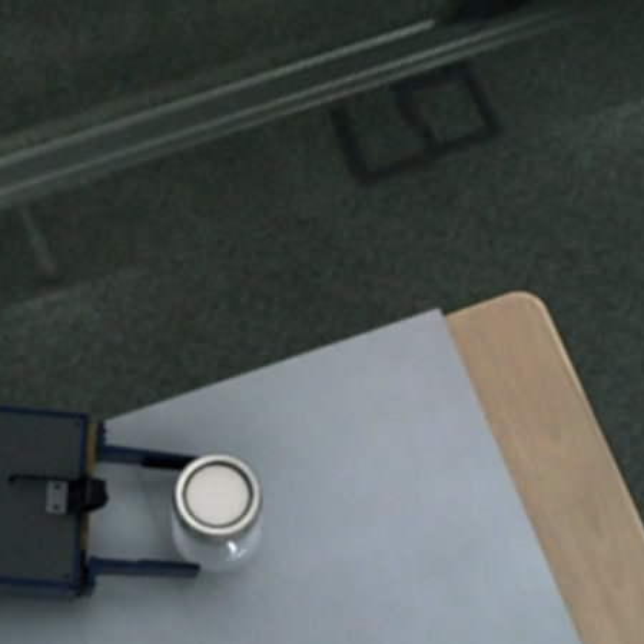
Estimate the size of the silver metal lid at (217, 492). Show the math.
Actual size ≈ 7.4 cm
Endpoints: (217, 454), (217, 543)
Size in pixels = 543 - 454 = 89 px
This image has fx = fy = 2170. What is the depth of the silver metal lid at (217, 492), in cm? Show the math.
Depth = focal length * actual size / size in pixels = 2170 * 7.4 / 89 = 180.4 cm
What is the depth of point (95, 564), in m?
1.80
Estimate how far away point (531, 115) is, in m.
2.69
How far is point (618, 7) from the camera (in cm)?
273.6
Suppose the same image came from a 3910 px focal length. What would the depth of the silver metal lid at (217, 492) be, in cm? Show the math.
Depth = focal length * actual size / size in pixels = 3910 * 7.4 / 89 = 325.1 cm
